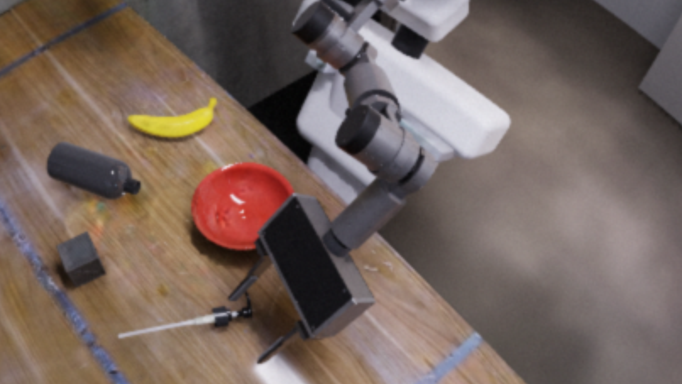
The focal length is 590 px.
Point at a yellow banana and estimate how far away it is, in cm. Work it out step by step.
Location: (156, 127)
Edges: (137, 130), (213, 114)
Span in pixels = sqrt((213 - 137)**2 + (130 - 114)**2) = 78 px
Actual span ~ 14.0 cm
Depth = focal length * actual span / span in pixels = 590 * 14.0 / 78 = 105.9 cm
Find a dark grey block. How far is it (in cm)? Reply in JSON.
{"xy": [82, 266], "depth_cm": 85.8}
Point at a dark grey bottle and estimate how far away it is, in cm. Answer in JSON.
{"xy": [114, 183], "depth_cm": 92.4}
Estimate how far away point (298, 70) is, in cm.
223.0
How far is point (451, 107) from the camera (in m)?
1.086
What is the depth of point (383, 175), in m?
0.591
